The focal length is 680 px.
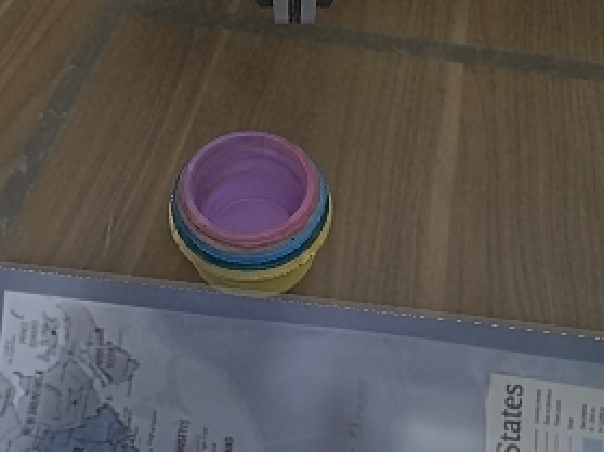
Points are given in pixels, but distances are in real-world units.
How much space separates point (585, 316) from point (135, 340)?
0.242 metres

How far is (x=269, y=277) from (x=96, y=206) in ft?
0.442

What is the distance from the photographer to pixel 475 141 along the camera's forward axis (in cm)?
44.6

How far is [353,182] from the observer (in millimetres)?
427

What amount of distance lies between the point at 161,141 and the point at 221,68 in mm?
77

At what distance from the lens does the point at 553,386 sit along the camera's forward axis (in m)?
0.325

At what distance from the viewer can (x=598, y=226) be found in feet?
1.358

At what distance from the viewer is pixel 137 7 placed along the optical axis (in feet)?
1.672

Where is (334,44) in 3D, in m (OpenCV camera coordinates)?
(0.024, -0.135, 0.492)

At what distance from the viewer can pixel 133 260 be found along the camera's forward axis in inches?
15.54

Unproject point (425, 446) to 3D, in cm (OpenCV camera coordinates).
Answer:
(5.7, 10.1, 32.8)

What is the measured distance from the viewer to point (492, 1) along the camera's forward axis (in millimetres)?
520

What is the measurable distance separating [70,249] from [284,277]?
0.133m

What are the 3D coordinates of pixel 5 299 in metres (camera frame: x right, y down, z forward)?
(-0.150, 0.036, 0.344)

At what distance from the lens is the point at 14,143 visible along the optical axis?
0.438m

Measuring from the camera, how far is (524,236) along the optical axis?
40.9 cm
